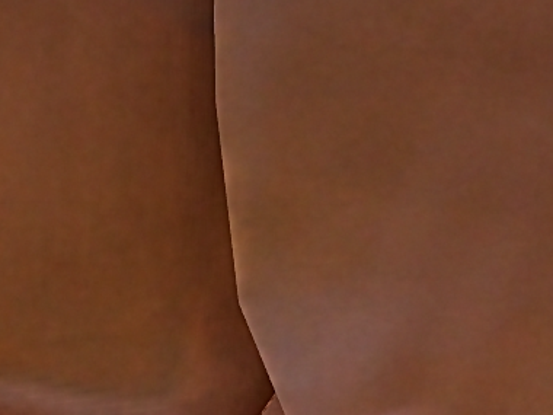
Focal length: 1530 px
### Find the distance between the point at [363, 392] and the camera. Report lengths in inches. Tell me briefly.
Looks like 6.9 inches.

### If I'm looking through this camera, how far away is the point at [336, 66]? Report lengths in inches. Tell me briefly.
Approximately 5.1 inches.

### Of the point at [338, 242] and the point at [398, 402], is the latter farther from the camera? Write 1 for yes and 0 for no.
1

